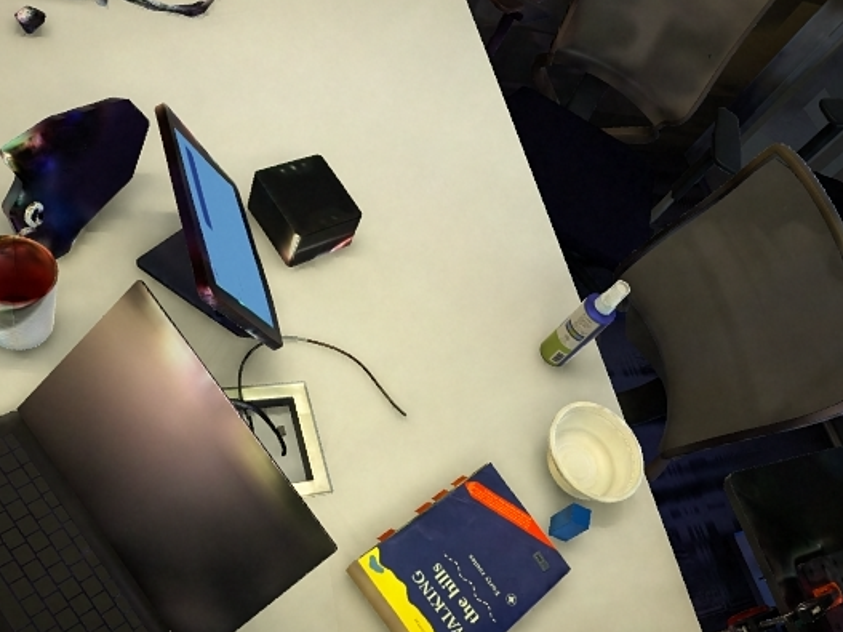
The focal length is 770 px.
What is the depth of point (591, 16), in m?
1.948
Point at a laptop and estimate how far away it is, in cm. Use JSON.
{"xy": [139, 517], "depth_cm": 81.6}
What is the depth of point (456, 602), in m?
0.927
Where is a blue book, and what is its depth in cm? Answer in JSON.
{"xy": [456, 604], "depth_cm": 92.7}
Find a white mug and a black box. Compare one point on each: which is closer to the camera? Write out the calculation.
White mug: at (11, 277), depth: about 88.9 cm
Black box: at (288, 205), depth: about 105.3 cm
Comparison: 88.9 < 105.3
Closer to the camera: white mug
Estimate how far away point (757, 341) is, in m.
1.324
